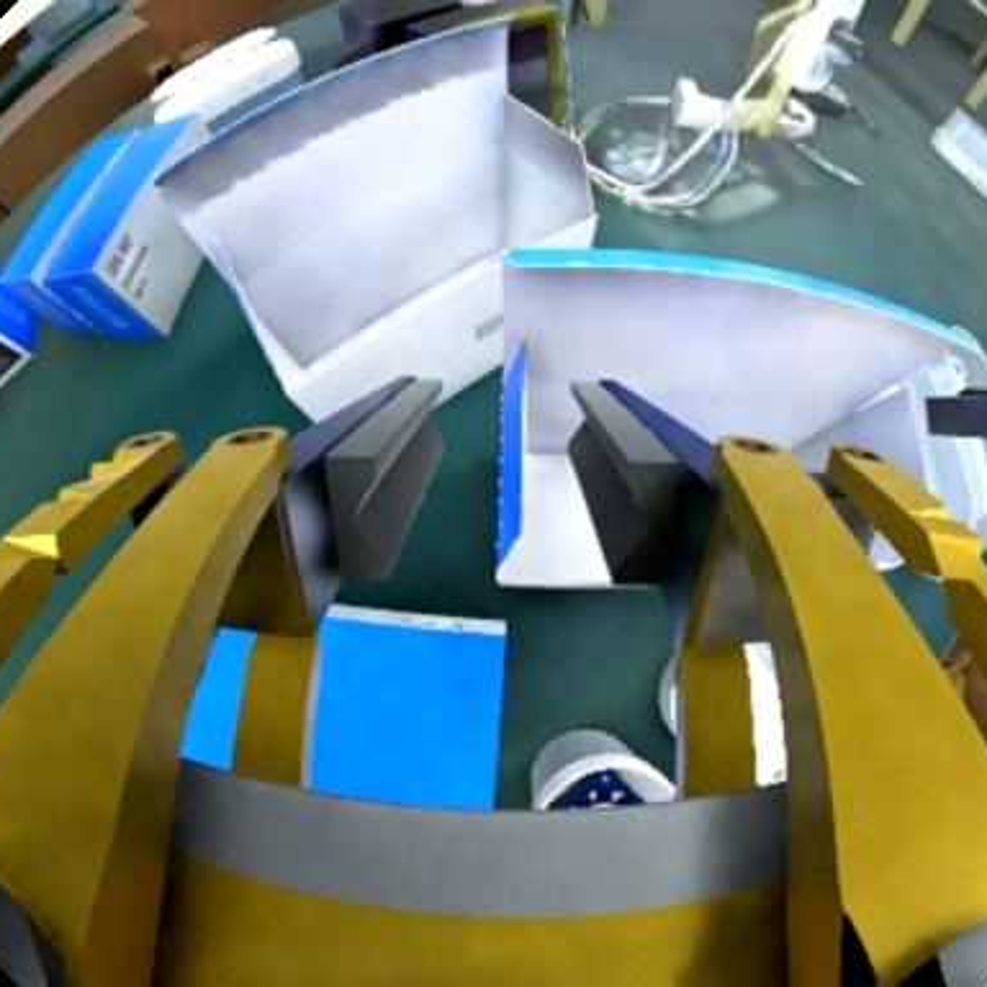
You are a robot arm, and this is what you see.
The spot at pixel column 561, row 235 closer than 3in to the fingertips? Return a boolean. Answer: False
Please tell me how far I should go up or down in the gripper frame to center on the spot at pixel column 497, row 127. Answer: 5.7in up.
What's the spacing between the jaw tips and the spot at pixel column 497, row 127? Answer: 8.6in.
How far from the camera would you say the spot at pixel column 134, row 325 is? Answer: 12.4in.
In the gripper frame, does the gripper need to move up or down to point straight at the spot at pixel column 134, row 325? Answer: Up.
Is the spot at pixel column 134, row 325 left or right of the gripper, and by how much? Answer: 13.0in to the left.
